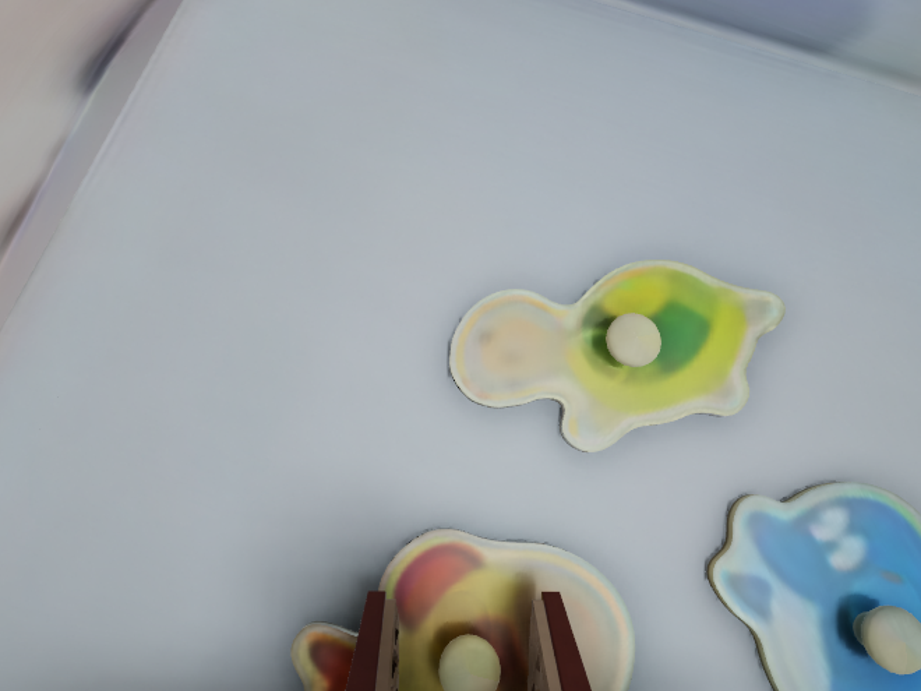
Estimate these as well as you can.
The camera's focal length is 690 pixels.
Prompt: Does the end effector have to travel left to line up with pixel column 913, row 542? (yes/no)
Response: No

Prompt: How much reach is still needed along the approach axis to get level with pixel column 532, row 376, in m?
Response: 0.037 m

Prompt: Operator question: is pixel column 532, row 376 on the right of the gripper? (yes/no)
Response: Yes

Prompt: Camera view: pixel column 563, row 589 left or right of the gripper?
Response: Right

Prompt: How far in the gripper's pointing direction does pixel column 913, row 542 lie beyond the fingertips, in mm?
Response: 18 mm

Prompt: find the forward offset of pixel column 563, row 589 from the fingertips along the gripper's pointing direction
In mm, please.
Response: 13 mm

